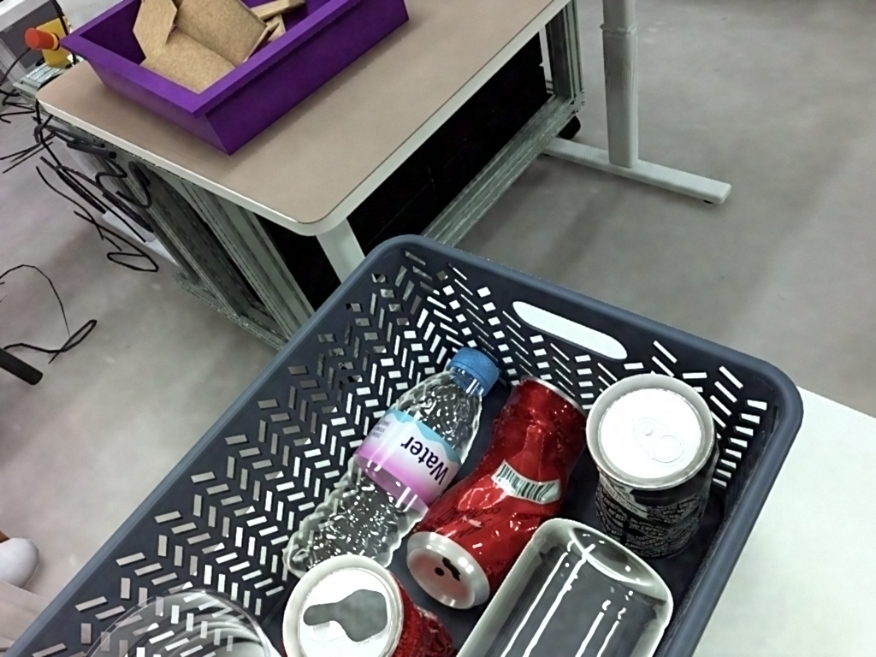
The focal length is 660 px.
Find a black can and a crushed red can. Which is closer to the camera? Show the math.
Black can: pixel (657, 425), depth: about 27.7 cm
Crushed red can: pixel (518, 458), depth: about 35.1 cm
Depths: 27.7 < 35.1
Closer: black can
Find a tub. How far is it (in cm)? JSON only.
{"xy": [263, 81], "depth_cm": 68.1}
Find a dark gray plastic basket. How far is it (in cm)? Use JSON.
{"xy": [727, 505], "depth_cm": 34.3}
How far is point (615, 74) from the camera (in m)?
1.53
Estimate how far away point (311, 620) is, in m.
0.28
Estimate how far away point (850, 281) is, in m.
1.41
